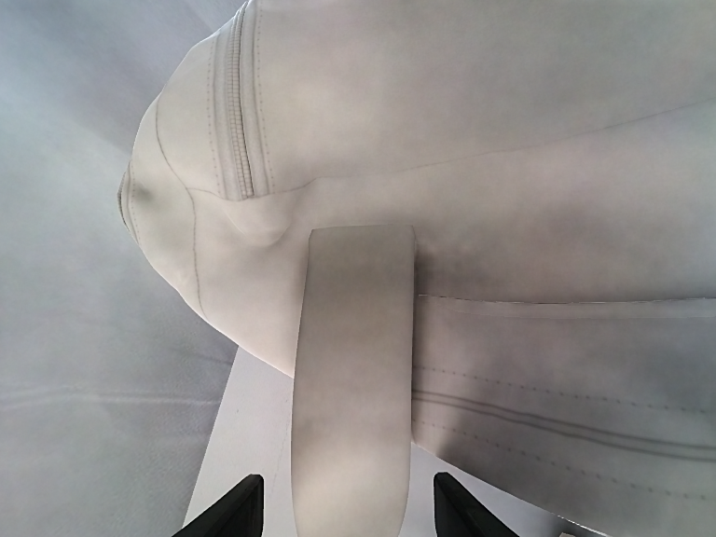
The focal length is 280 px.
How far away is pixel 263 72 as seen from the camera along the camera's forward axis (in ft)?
0.383

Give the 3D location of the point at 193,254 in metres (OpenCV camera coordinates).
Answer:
(-0.088, -0.007, 0.148)

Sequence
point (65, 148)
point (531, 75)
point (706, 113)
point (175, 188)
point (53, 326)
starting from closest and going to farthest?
point (706, 113)
point (531, 75)
point (175, 188)
point (53, 326)
point (65, 148)

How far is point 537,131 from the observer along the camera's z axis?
104 millimetres

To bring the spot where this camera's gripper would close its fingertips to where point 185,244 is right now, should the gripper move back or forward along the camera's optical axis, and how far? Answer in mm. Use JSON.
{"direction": "forward", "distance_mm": 52}

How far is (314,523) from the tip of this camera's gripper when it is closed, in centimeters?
1.3

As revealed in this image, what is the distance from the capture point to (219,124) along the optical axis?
11.6cm

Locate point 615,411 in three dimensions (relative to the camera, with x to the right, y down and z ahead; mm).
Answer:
(71, 39, 76)

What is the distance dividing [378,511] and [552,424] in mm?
60

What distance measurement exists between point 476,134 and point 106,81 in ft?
1.161

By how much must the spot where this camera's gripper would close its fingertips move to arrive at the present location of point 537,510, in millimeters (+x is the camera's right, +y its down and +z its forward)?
(90, 38, 37)

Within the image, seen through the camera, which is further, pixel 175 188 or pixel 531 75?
pixel 175 188

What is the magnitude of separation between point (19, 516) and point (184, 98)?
303 mm

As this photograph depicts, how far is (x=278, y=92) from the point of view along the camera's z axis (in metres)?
0.119

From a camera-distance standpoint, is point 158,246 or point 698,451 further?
point 158,246

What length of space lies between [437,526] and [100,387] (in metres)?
0.287

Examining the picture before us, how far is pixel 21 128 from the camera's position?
0.714ft

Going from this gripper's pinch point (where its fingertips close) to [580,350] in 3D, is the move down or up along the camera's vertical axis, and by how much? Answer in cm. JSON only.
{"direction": "up", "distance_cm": 5.3}

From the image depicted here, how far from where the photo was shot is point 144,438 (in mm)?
256

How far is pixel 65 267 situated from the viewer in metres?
0.228

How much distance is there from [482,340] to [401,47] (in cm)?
12.9

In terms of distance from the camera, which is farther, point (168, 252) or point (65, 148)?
point (65, 148)

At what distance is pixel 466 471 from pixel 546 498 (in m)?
0.022

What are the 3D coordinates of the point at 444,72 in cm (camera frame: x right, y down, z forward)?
(3.7, -8.4, 11.7)

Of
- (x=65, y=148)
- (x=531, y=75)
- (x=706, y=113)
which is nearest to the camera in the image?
(x=706, y=113)

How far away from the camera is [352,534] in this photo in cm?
8.8

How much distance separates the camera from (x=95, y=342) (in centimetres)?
23.6
